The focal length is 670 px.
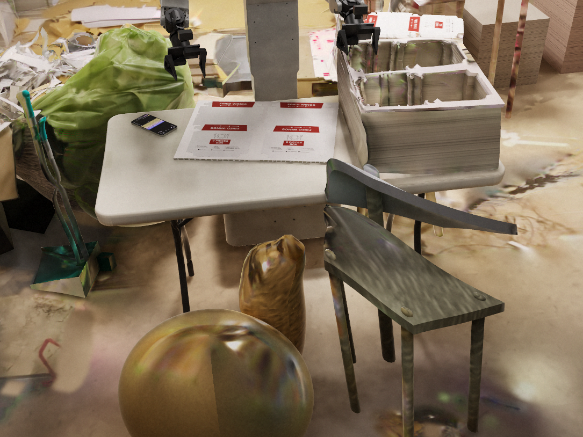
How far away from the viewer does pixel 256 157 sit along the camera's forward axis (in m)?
2.13

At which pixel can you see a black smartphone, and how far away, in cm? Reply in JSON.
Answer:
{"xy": [145, 123], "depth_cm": 232.3}

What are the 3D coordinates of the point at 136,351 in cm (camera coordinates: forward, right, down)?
(193.4, -44.9, 38.5)

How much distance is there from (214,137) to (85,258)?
0.91 meters

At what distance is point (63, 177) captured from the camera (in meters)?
2.78

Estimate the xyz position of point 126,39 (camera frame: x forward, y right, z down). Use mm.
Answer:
(2579, -634, -687)

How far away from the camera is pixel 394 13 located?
2.72 meters

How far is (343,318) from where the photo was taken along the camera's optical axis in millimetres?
1917

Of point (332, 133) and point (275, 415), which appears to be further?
point (332, 133)

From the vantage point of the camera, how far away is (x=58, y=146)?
2.60m

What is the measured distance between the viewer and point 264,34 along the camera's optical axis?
242.0 centimetres

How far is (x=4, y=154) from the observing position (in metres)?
2.73

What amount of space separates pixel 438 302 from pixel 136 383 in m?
0.86

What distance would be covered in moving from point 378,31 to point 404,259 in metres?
0.75

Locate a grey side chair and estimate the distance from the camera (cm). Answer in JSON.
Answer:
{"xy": [368, 267], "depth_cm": 182.5}

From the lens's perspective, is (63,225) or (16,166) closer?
(63,225)

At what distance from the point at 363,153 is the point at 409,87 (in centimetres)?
28.2

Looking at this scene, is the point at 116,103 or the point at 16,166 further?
the point at 16,166

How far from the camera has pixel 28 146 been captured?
2.81m
